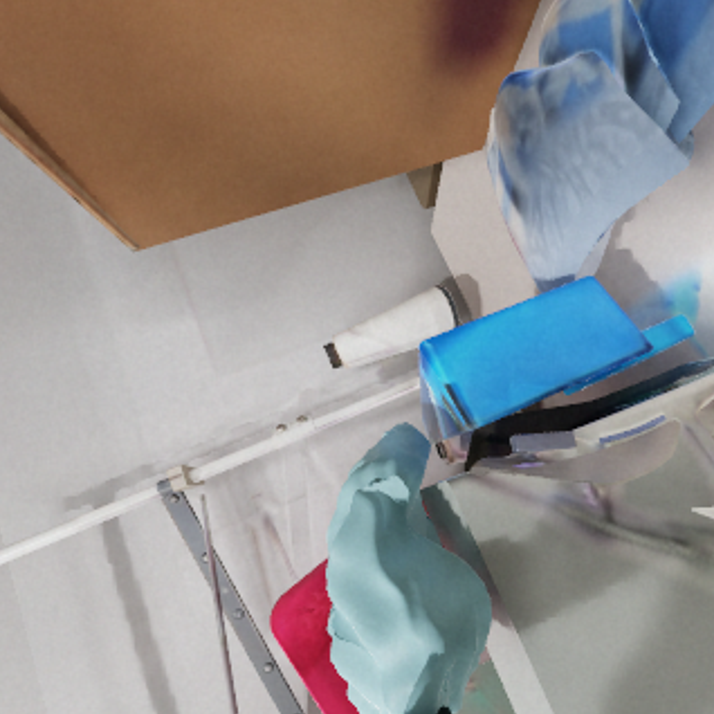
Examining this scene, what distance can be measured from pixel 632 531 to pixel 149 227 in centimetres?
42.7

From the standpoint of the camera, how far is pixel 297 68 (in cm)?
29.6

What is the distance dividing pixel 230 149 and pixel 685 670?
43.9 cm

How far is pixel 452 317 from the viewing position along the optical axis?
493 mm

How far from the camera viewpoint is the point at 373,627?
14.1 centimetres

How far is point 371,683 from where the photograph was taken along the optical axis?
148 mm

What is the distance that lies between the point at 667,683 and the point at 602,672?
0.106 ft

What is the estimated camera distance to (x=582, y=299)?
21.6 centimetres

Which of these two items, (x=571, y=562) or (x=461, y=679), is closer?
(x=461, y=679)

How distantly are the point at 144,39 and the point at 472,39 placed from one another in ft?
0.730

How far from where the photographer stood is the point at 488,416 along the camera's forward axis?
19.2 cm

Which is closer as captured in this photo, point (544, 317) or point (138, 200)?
point (544, 317)

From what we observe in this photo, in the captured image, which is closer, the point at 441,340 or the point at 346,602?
the point at 346,602

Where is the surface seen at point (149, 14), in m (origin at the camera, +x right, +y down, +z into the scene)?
(-0.099, -0.171, 0.250)

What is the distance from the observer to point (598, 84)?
180mm

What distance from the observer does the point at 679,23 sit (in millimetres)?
158

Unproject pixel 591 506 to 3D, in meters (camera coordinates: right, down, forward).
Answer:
(0.118, 0.075, 0.150)
